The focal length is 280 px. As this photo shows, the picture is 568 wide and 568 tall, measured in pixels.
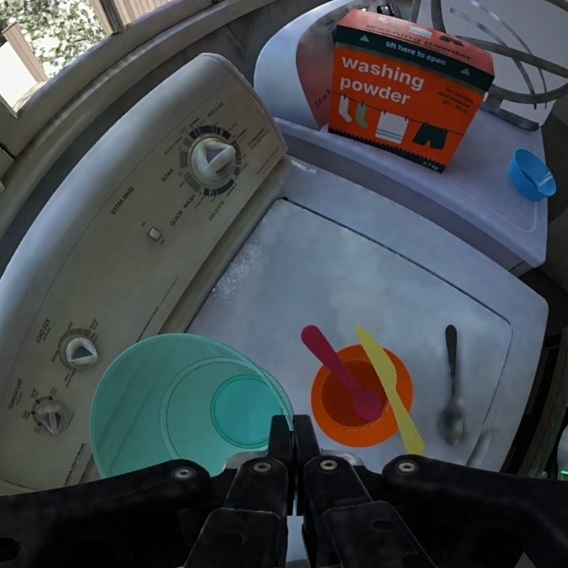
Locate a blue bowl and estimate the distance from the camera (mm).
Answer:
(537, 178), 420 mm

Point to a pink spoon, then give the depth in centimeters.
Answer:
(362, 398), 32.0 centimeters

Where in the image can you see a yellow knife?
[412, 435]

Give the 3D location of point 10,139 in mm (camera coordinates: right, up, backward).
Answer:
(-427, 227, -254)

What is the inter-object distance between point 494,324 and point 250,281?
375 millimetres

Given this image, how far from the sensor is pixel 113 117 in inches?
15.72

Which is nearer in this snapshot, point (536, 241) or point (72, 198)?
point (72, 198)

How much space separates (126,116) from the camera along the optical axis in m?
0.27

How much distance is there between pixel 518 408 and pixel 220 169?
0.56 metres

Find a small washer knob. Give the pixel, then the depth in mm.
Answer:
(83, 355), 253 mm

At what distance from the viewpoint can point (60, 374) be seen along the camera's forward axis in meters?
0.25

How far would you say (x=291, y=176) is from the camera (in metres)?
0.44

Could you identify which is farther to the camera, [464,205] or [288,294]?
[464,205]

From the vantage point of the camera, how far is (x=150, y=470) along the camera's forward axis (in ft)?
0.17

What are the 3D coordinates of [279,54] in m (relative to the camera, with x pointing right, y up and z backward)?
(-0.006, 0.396, -0.382)

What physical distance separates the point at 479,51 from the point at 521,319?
1.382ft

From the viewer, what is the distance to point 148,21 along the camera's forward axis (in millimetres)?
332

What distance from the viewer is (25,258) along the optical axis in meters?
0.21

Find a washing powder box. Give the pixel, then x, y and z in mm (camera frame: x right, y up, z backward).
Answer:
(386, 78), at (150, 297, -320)

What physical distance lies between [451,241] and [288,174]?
0.28m

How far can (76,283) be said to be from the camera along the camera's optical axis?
9.85 inches

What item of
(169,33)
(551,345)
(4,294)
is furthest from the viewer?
(551,345)

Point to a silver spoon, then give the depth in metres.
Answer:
(448,428), 0.304 metres
